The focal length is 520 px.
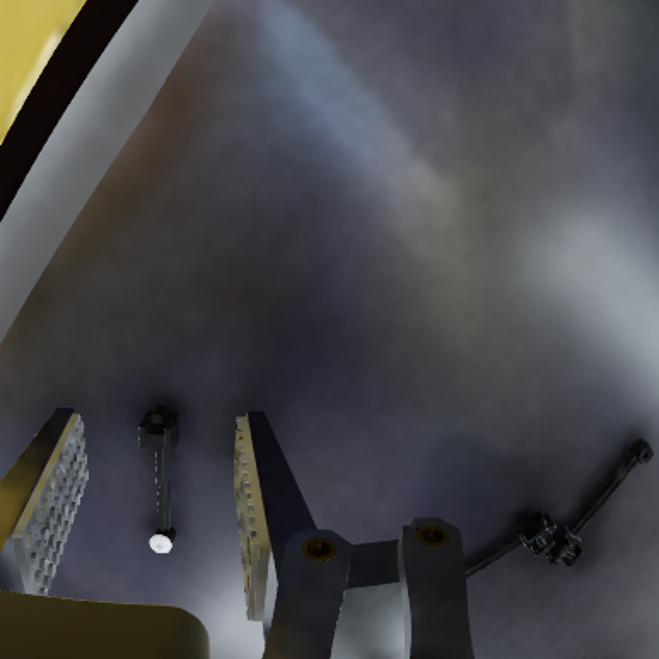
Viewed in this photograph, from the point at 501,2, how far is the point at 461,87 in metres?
0.029

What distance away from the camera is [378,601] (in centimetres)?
8.1

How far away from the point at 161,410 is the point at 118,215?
0.057m

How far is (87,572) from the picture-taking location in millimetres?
164

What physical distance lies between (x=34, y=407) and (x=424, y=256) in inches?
5.01

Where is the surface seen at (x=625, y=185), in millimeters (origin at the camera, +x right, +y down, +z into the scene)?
(90, -38, 135)

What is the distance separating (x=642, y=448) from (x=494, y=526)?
55mm

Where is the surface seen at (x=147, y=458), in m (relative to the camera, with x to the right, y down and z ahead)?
(-0.055, 0.041, 0.151)

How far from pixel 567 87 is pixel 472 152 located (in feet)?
0.121

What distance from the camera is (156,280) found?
0.451 ft

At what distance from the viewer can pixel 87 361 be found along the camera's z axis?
0.469ft

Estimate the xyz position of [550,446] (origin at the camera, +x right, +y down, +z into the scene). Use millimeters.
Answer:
(71, 37, 154)

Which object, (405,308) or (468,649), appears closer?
(468,649)

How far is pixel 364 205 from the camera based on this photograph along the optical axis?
0.441 ft

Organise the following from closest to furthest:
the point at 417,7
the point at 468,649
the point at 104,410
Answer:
the point at 468,649 < the point at 417,7 < the point at 104,410

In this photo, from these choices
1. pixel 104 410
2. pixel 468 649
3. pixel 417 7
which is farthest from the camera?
pixel 104 410

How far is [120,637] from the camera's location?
0.025m

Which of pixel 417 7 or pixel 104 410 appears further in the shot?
pixel 104 410

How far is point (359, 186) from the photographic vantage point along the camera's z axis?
0.436 ft

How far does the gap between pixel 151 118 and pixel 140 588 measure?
15.9cm

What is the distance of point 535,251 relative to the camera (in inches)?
5.47

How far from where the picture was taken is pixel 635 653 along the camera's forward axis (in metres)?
0.187
